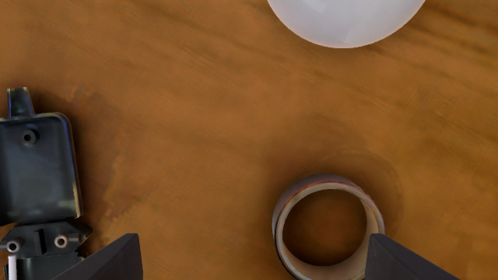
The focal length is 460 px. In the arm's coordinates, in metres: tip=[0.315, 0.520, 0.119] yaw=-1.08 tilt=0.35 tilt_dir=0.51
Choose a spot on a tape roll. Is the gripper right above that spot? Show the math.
Tape roll: at (293, 264)
Spot straight below the gripper: (252, 190)
Error right in the image ≈ 0.016 m
Error up in the image ≈ -0.025 m
Image right, in the arm's axes = (cos(yaw), sin(yaw)) = (cos(-1.08), sin(-1.08)) = (0.471, -0.882)
Image up, in the arm's axes = (-sin(yaw), cos(yaw)) = (0.882, 0.471)
Move = error right * image right + error up * image up = 0.016 * (0.471, -0.882) + (-0.025) * (0.882, 0.471) = (-0.015, -0.026) m
Target = tip + move = (0.315, 0.520) + (-0.015, -0.026) = (0.300, 0.494) m
Distance to move = sqrt((-0.015)^2 + (-0.026)^2) = 0.030 m
Lined up (within 0.02 m)? 0.030 >= 0.02, so no
